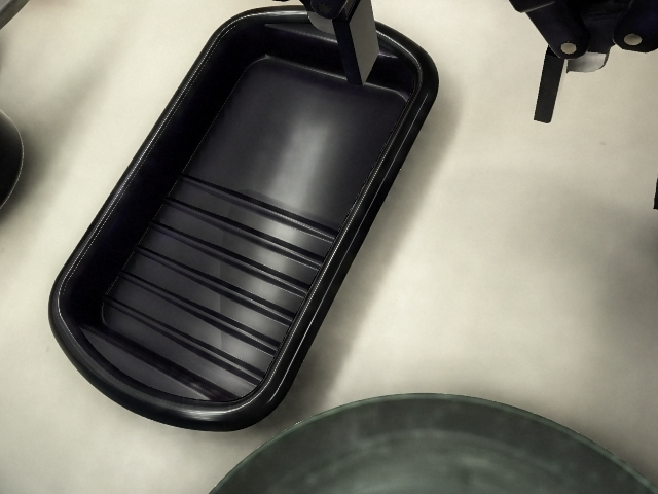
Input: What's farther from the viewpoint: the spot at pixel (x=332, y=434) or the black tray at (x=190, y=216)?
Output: black tray at (x=190, y=216)
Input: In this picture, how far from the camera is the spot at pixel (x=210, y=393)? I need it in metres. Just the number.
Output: 0.289
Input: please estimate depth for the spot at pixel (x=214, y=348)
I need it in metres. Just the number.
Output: 0.319
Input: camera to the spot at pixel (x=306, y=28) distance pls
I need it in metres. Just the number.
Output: 0.359
